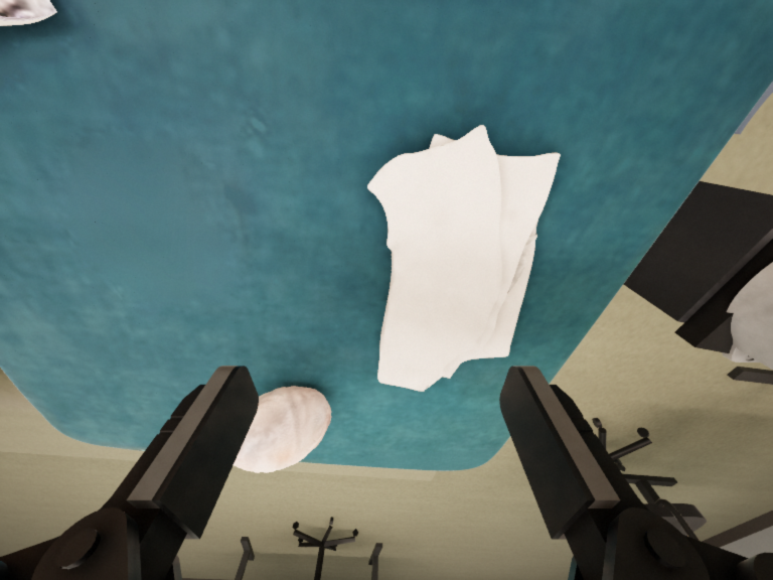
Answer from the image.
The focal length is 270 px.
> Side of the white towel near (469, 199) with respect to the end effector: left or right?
Right
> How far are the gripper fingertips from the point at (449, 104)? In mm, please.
About 199 millimetres
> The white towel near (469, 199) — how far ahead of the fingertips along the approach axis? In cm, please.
About 14.9 centimetres
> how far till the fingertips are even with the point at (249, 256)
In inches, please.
About 6.8 inches
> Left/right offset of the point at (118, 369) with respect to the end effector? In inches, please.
13.4 inches left
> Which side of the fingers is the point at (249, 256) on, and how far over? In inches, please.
5.2 inches left
